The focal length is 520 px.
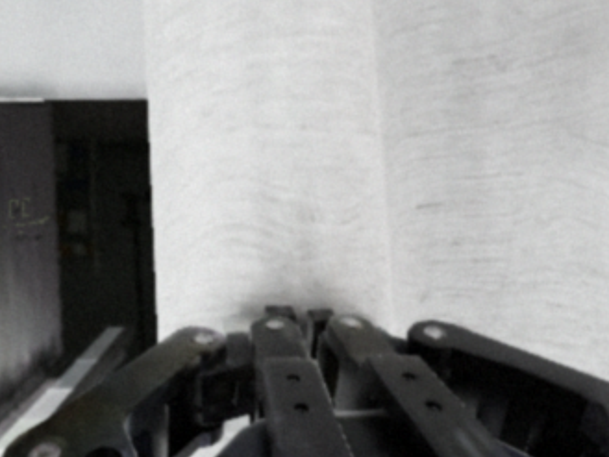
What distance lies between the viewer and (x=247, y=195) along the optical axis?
0.15 meters

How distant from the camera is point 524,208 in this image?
25.4 cm

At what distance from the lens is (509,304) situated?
0.26m

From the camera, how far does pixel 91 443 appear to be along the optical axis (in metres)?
0.08

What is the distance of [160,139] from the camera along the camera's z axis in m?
0.17

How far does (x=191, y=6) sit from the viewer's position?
6.21 inches
